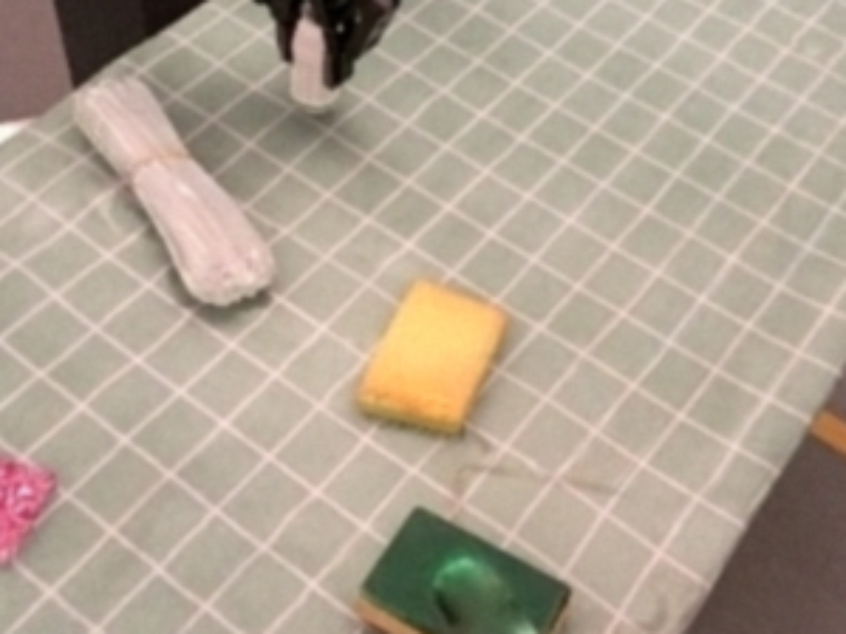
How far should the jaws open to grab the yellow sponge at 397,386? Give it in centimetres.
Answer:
7.0
